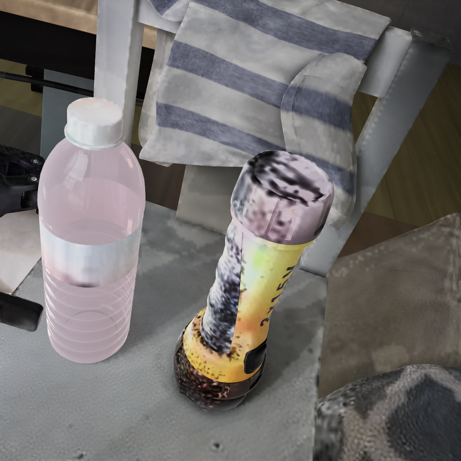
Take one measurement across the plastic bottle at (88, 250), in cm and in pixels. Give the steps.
Real span ~ 5.8 cm
Edges: (41, 247), (138, 255)
Apparent span = sqrt((138 - 41)**2 + (255 - 247)**2) = 97 px
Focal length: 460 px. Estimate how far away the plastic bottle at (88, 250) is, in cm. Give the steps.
Depth = focal length * real span / apparent span = 460 * 5.8 / 97 = 27.5 cm
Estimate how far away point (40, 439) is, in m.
0.30
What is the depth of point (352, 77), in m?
0.33
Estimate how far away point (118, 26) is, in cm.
35.9
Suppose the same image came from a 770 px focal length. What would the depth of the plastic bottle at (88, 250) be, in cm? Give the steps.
Depth = focal length * real span / apparent span = 770 * 5.8 / 97 = 46.0 cm
